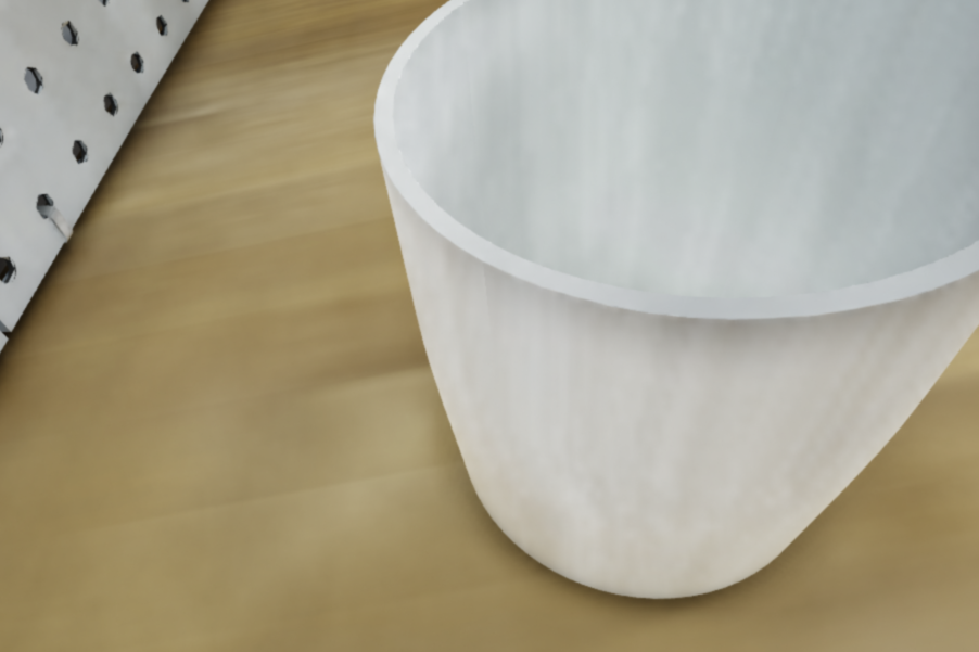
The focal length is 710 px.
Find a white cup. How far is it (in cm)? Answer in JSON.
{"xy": [859, 160], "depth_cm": 11.2}
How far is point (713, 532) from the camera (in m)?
0.098
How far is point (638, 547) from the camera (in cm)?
10.6
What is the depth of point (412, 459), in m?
0.154
